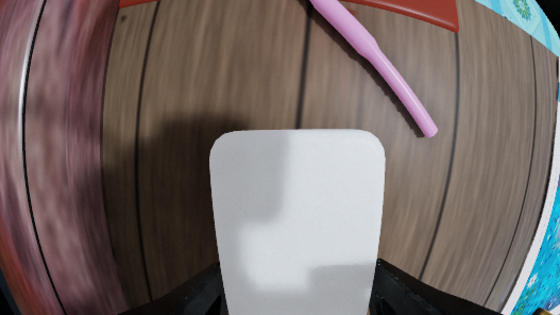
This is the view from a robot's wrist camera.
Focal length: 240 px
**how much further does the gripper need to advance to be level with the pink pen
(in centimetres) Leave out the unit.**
4.3

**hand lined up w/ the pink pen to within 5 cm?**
No.

